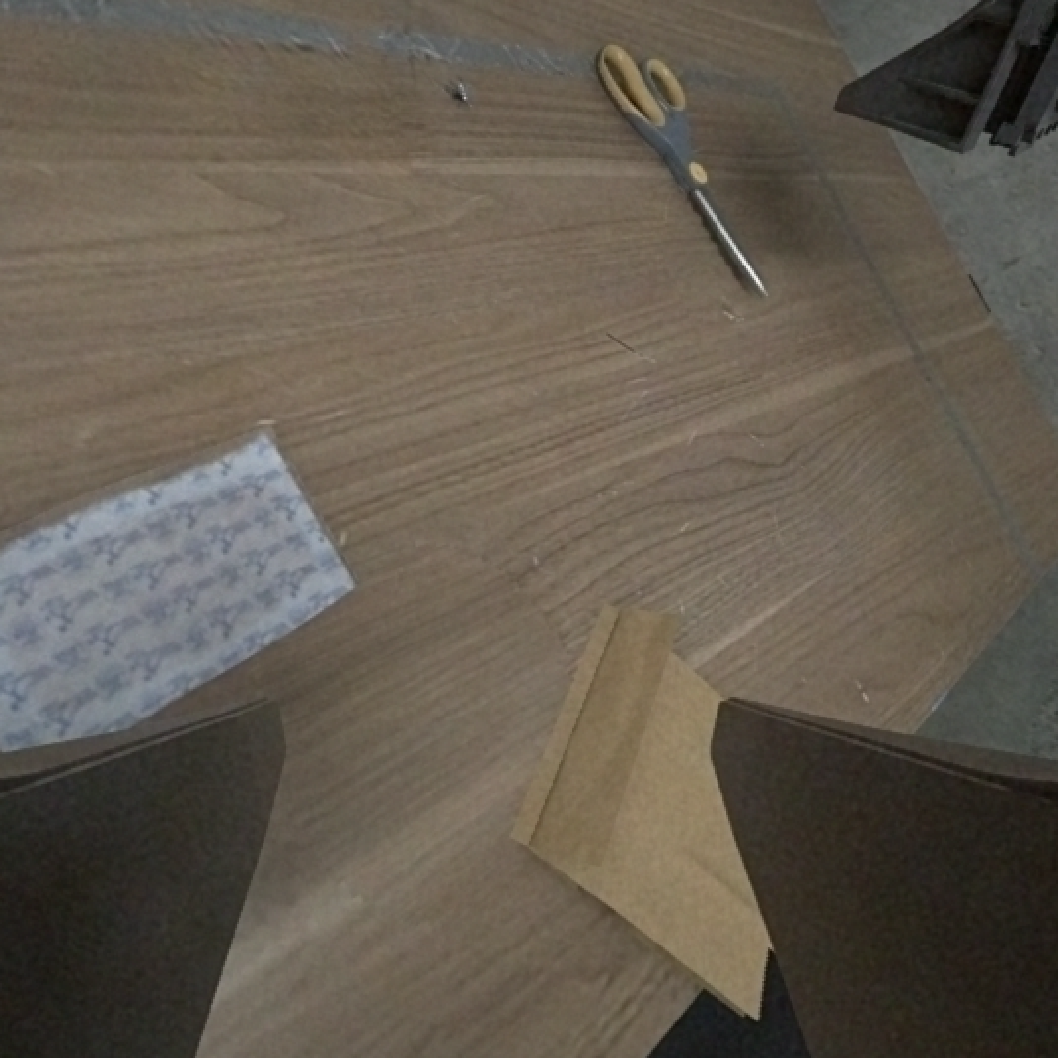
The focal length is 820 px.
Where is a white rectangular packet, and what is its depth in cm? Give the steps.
Pixel: (99, 603)
Edge pixels: (104, 485), (185, 694)
Span in pixels = √((185 − 104)² + (694 − 485)²) = 224 px
Physical span ≈ 7.2 cm
Depth = focal length × physical span / span in pixels = 820 × 7.2 / 224 = 26.4 cm
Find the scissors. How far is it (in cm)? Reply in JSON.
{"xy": [670, 133], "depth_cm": 56.2}
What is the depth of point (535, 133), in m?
0.49
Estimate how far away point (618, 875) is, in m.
0.32
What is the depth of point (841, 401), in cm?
59.1
